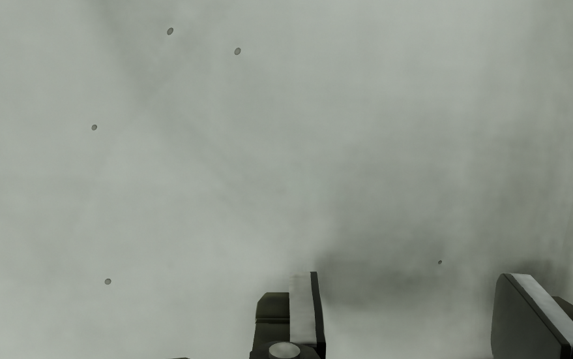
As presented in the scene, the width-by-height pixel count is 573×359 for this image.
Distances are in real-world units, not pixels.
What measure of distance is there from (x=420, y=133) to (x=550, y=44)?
0.109 feet

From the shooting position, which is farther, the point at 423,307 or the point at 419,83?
the point at 423,307

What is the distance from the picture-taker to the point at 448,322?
0.610ft

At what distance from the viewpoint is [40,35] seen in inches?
6.01

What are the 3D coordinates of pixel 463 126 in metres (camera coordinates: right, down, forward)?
(0.040, -0.012, 0.162)

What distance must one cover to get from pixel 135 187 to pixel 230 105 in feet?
0.102

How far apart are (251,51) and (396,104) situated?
0.034 meters

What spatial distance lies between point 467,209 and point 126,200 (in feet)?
0.267

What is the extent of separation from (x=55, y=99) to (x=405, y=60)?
0.078 m

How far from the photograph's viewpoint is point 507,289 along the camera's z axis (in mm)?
157

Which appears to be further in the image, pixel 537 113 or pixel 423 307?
pixel 423 307

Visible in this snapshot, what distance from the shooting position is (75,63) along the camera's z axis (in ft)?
0.510

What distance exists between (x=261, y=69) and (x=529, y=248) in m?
0.079

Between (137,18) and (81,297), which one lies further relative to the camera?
(81,297)

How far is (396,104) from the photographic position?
0.160 meters

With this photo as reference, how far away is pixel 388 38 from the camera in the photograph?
0.503 feet

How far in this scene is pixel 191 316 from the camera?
0.185 metres

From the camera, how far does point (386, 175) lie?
16.7 centimetres

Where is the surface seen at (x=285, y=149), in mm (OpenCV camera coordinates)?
(0, -7, 165)

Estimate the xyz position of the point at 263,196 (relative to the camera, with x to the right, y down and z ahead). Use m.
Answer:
(-0.005, 0.004, 0.170)

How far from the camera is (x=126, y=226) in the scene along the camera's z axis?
0.569ft
